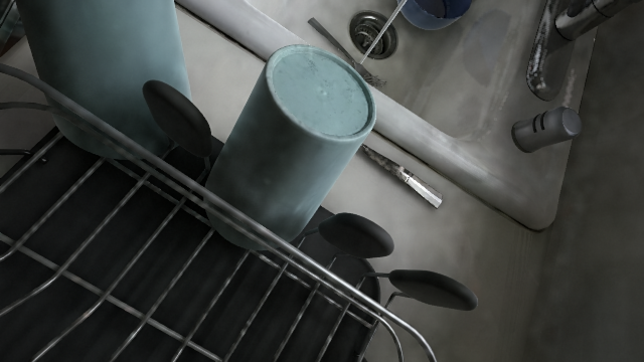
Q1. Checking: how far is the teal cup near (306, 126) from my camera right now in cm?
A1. approximately 10.2 centimetres

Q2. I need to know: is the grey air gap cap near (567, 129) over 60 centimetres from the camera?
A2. no

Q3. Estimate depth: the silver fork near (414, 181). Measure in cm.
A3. approximately 29.5 centimetres

